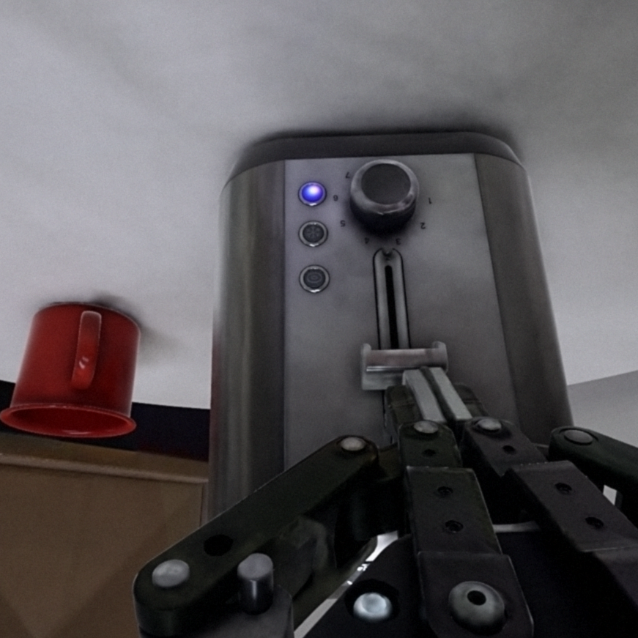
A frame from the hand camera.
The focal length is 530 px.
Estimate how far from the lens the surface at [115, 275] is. 35.7 centimetres.
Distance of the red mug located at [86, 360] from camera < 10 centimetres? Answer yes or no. No.
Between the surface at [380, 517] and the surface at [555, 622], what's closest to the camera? The surface at [555, 622].
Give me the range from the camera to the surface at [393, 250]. 20.5 centimetres.
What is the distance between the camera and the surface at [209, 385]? 58.0 centimetres.
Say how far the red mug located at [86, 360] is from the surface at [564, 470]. 31.6 centimetres.
